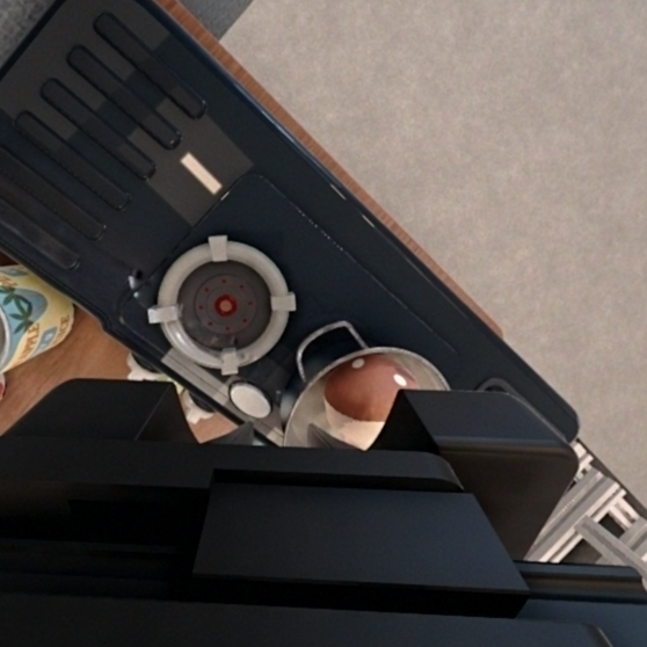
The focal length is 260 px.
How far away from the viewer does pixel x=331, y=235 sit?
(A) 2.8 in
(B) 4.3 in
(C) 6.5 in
(C)
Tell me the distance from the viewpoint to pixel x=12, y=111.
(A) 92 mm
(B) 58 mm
(A)
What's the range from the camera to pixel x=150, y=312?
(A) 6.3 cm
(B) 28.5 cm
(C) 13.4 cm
(C)
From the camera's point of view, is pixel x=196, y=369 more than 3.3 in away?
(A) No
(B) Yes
(B)
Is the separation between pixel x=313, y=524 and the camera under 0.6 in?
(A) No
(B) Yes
(A)
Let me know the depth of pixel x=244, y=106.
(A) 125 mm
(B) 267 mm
(A)
